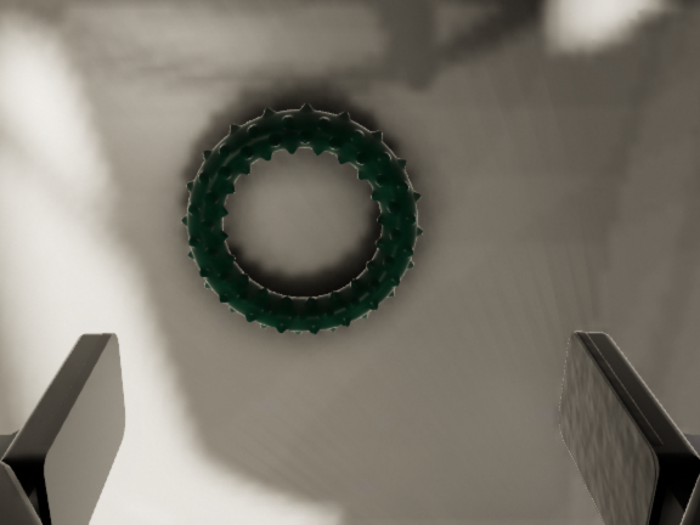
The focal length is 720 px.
Looking through the camera, the green ring at (250,145) is about 17.6 cm away.
Looking through the camera, pixel (573,135) is about 18.8 cm away.
Looking through the camera, pixel (163,208) is about 19.2 cm away.
